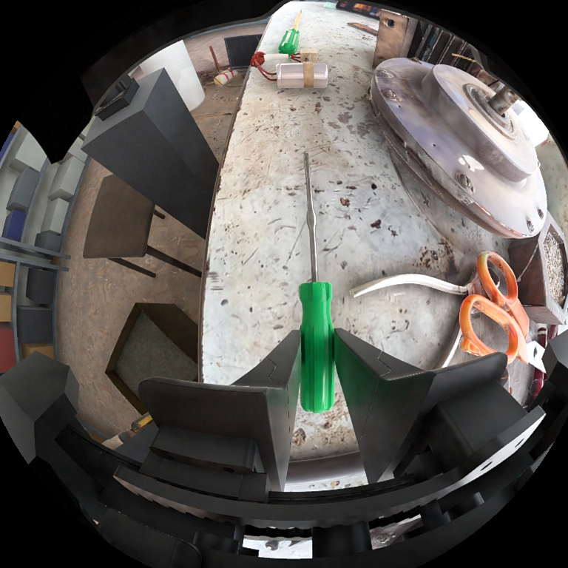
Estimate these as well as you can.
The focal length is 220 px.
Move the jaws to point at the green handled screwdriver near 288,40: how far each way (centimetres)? left: 1.5 and up: 30.8
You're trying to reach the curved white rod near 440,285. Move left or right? right
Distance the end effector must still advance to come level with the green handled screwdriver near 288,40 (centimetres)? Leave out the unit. 12.6
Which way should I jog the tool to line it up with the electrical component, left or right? right
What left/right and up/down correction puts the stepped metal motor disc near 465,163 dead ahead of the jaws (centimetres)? right: 9.5 and up: 10.4
